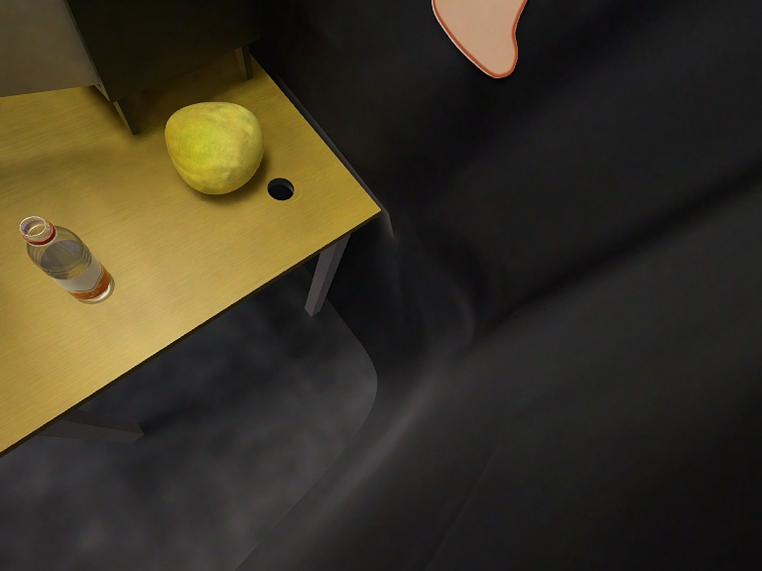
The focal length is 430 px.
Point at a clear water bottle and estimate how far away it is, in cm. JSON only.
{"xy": [77, 275], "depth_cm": 61.3}
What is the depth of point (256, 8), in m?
0.793
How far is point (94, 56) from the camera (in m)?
0.645
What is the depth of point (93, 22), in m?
0.607
